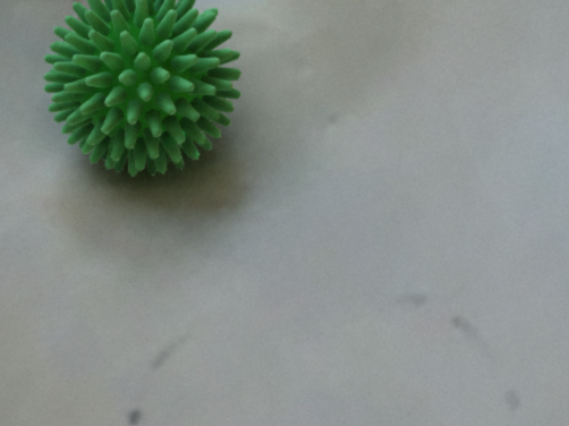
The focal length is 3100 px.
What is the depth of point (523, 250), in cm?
63.6
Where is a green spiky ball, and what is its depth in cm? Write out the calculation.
Location: (168, 85)
Edges: (43, 88), (235, 88)
Size in the image = 235 - 43 = 192 px
Real size ≈ 4.2 cm
Distance = focal length × real size / size in the image = 3100 × 4.2 / 192 = 67.8 cm
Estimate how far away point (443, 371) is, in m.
0.613
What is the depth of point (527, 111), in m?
0.667
